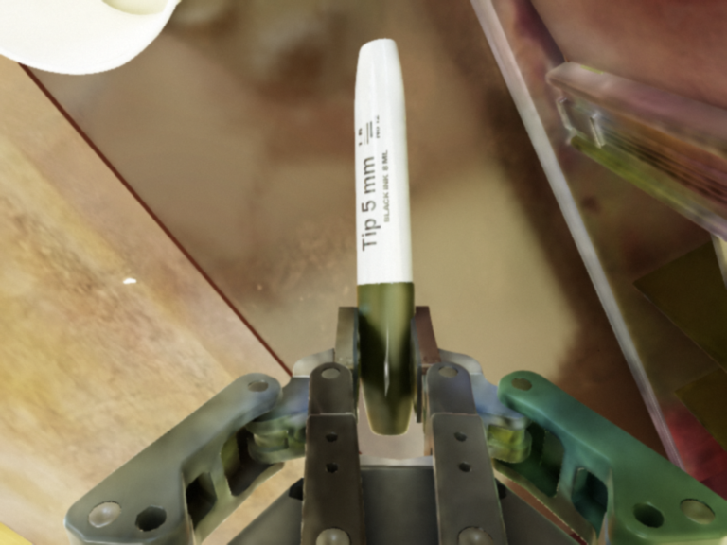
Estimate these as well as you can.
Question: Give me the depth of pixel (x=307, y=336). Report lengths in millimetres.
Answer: 391 mm

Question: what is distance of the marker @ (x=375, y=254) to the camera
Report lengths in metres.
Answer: 0.186 m

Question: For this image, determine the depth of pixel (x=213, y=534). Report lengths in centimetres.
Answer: 51.1 cm

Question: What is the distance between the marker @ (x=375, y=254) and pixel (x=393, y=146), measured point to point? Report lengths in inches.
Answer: 1.5 in

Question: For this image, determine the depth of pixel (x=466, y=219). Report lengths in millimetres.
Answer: 361 mm

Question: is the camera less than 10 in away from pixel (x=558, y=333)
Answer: No

